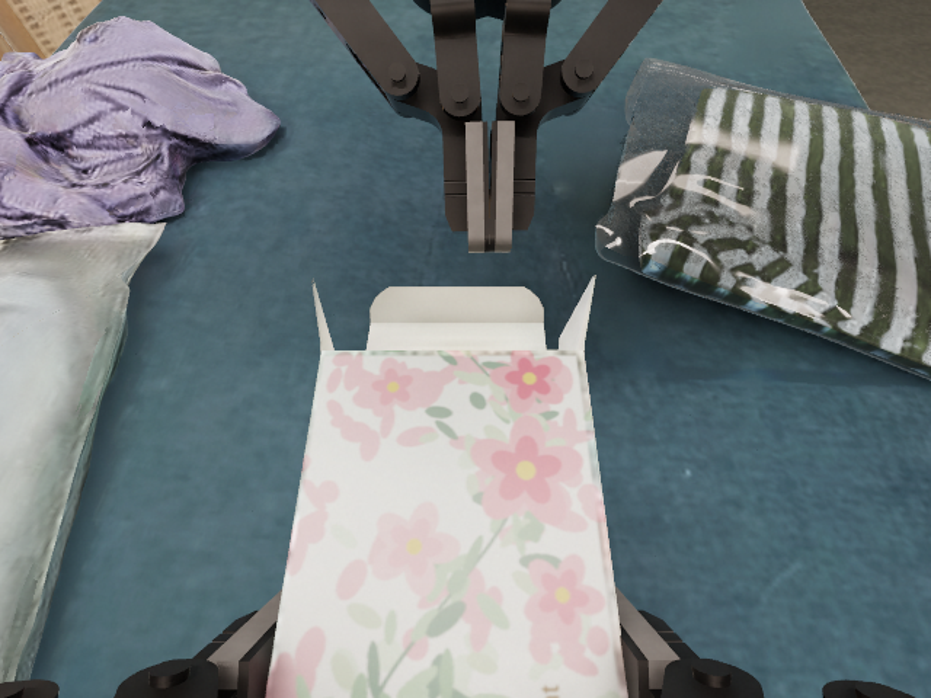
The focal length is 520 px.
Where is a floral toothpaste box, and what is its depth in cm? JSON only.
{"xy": [447, 489], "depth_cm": 9.9}
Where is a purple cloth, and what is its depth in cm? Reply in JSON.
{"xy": [58, 146], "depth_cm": 35.7}
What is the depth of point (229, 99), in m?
0.39
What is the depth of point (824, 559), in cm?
23.2
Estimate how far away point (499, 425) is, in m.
0.11
